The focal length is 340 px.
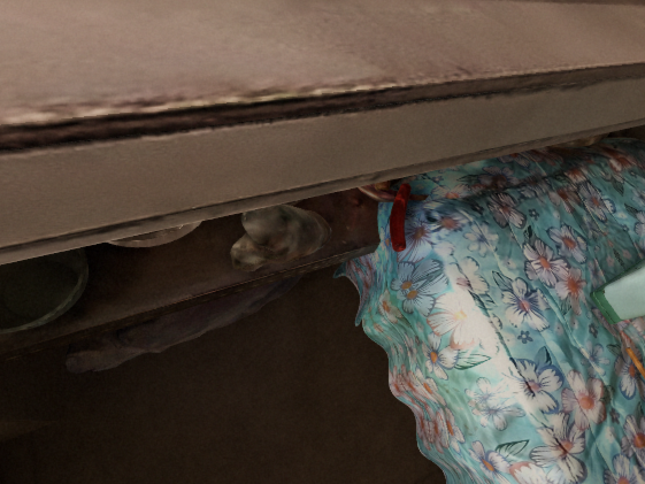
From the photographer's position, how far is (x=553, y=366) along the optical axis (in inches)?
15.48

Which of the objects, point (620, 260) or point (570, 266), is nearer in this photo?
point (570, 266)

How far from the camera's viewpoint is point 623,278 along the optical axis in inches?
15.97

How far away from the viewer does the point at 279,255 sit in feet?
1.693

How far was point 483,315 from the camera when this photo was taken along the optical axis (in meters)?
0.431

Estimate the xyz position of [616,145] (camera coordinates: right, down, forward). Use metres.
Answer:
(0.618, -0.196, 0.611)

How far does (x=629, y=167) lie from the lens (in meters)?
0.580

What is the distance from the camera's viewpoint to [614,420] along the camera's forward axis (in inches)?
14.74

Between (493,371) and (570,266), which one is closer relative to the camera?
(493,371)

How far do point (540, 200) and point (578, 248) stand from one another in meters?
0.097

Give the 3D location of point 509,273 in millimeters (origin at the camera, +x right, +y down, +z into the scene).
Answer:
(280, 48, 448)

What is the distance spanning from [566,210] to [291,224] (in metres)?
0.445

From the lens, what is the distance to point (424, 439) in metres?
0.590

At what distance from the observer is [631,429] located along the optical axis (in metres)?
0.371

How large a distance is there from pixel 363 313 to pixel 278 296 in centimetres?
20.5

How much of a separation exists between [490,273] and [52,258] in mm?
613

